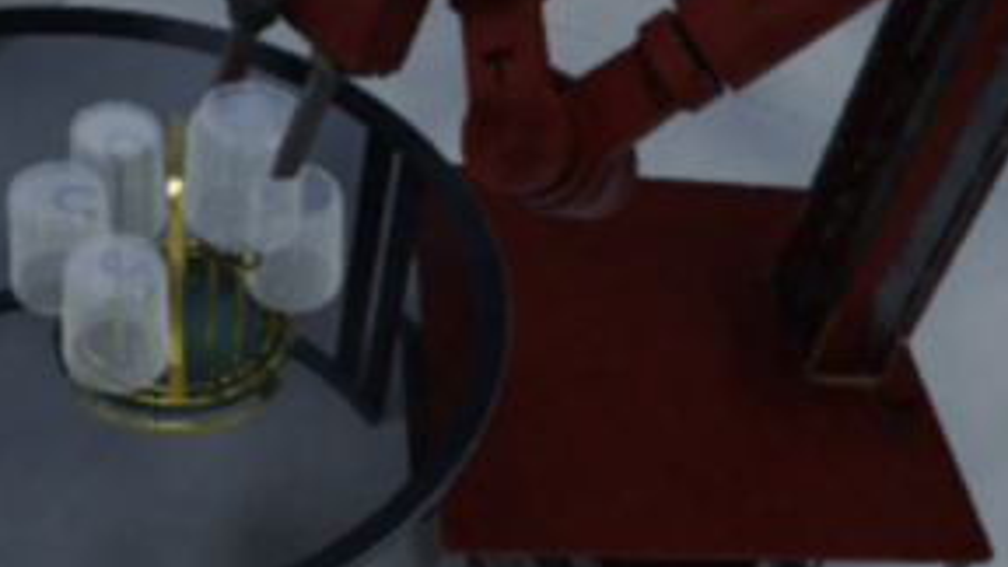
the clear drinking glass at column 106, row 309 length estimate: 12 centimeters
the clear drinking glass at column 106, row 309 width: 7 centimeters
